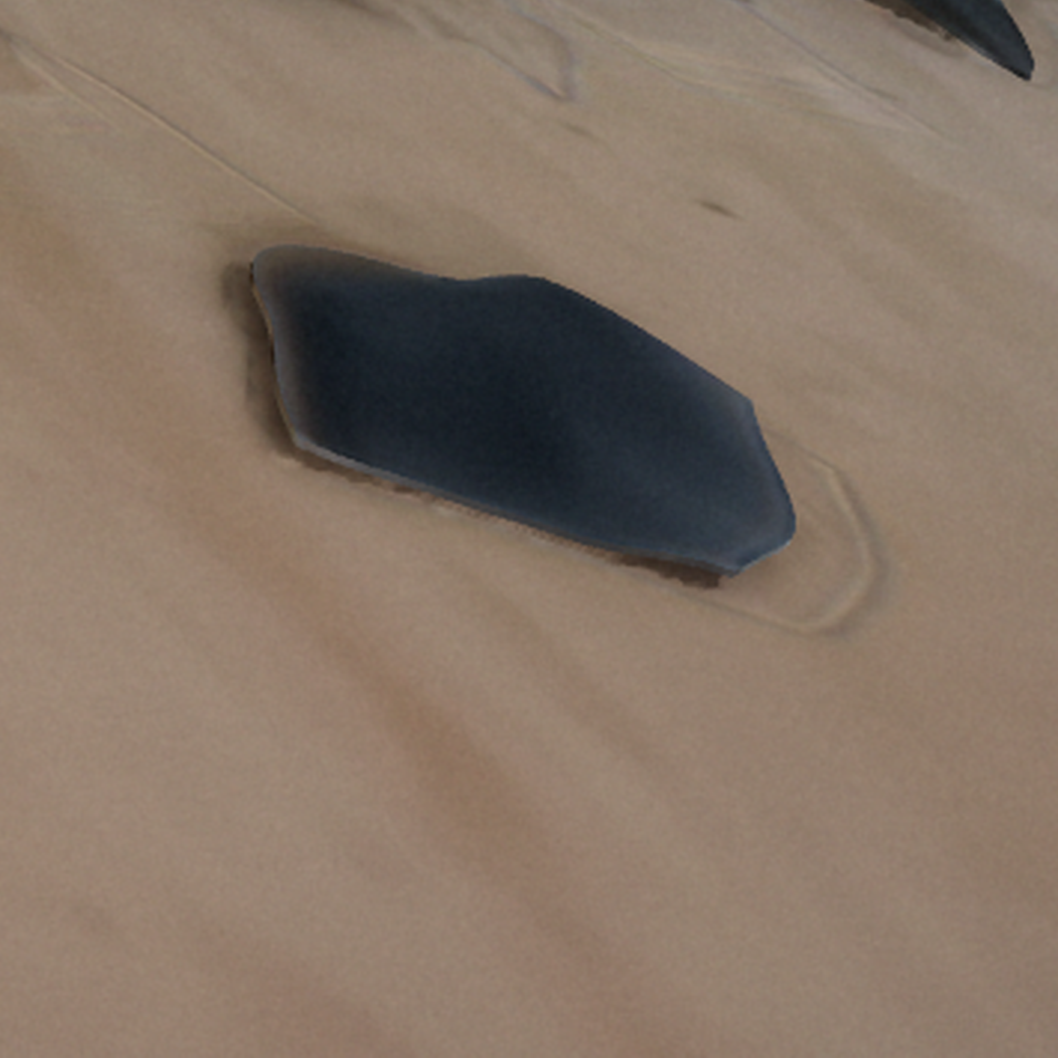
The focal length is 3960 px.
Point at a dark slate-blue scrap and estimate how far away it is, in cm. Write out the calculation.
Location: (615, 469)
Opposite edges: (262, 311), (786, 486)
Apparent size = sqrt((786 - 262)^2 + (486 - 311)^2) = 552 px
Real size ≈ 8.3 cm
Depth = focal length * real size / apparent size = 3960 * 8.3 / 552 = 59.5 cm
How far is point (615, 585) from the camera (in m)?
0.56
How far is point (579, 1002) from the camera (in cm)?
46.1
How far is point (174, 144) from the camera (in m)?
0.63
